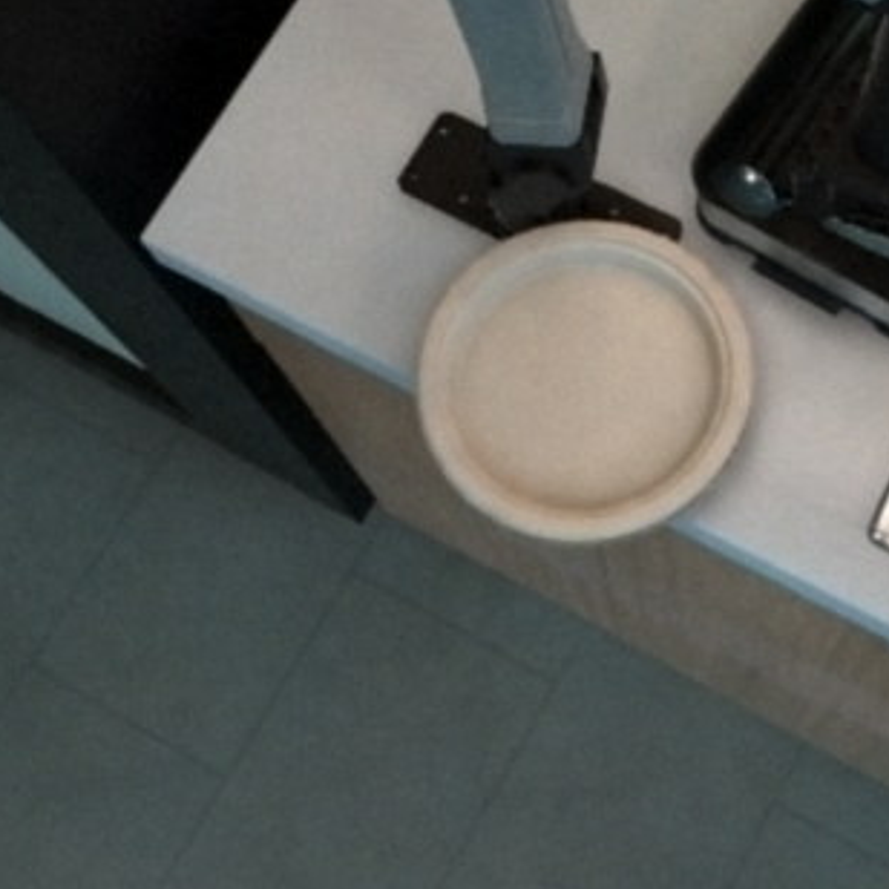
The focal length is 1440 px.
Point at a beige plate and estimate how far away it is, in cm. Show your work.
Location: (622, 329)
Edges: (415, 381), (753, 381)
Apparent size = 753 − 415 = 338 px
True size ≈ 22.2 cm
Distance from the camera = focal length × true size ÷ apparent size = 1440 × 22.2 ÷ 338 = 94.6 cm
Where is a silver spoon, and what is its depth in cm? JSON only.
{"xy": [743, 194], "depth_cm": 93.1}
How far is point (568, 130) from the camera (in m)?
0.849
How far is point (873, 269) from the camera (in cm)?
96.4
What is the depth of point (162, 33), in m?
1.015
